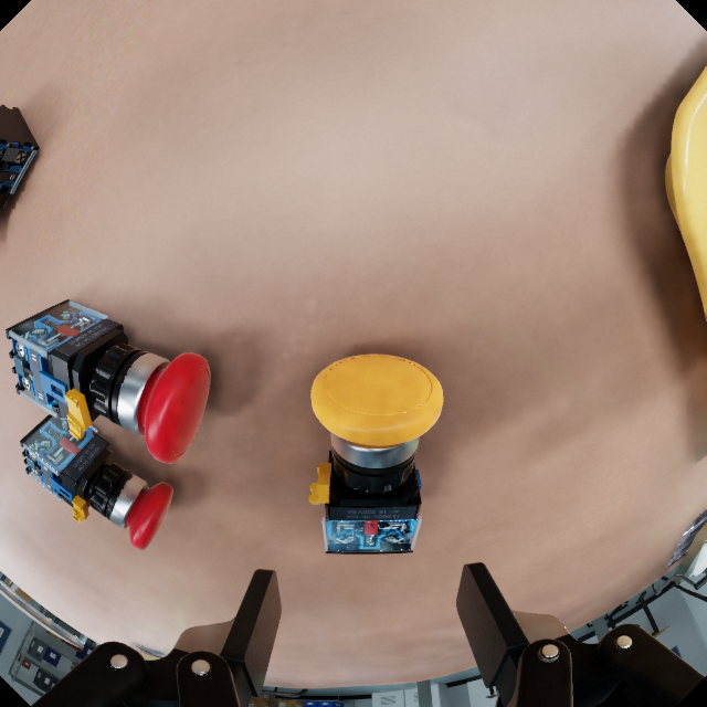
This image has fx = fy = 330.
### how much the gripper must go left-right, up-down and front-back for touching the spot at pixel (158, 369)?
Estimate: 6.8 cm to the left, 7.1 cm up and 0.7 cm forward.

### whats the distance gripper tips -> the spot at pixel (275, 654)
Close to 37.4 cm.

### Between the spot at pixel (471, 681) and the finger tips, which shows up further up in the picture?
In the picture, the finger tips appear further up.

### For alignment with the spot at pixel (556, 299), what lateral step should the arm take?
Close to 6.9 cm to the right.

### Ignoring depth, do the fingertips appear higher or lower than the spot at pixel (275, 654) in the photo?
The fingertips are higher in the photo.

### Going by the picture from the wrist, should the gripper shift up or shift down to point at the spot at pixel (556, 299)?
Shift up.

